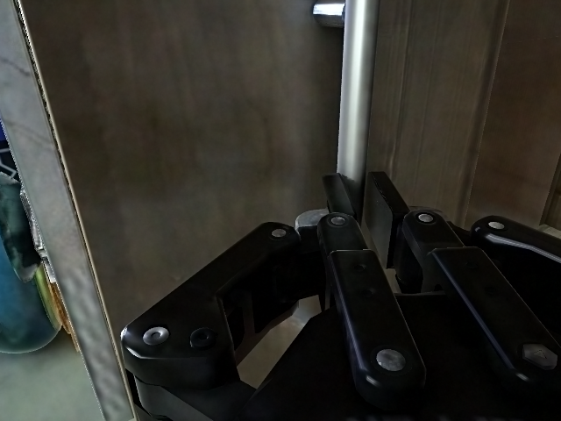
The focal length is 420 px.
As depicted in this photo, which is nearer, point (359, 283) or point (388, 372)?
point (388, 372)

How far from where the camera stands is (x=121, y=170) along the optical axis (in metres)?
0.149

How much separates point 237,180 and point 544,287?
11.0 cm

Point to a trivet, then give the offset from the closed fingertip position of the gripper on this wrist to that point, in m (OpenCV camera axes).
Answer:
(64, 322), offset (-0.354, 0.174, 0.447)

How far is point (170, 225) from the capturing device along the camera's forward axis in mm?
167

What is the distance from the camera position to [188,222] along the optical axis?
170 mm

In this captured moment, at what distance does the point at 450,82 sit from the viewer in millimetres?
201

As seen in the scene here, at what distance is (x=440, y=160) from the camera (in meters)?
0.219

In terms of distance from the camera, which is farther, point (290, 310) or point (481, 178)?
point (481, 178)

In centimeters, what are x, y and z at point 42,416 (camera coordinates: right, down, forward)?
(-32.5, 28.0, 55.9)

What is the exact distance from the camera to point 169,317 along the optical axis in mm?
90

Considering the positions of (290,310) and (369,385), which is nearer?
(369,385)

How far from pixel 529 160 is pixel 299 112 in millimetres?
734

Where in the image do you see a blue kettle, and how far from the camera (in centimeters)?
[24,325], 59.4 centimeters

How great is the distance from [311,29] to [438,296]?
11.0cm

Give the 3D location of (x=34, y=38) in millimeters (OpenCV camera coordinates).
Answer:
(-72, -51, 120)

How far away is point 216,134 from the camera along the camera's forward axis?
160 millimetres

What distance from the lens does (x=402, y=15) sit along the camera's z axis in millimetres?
175

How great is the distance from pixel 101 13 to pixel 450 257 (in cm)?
12.2
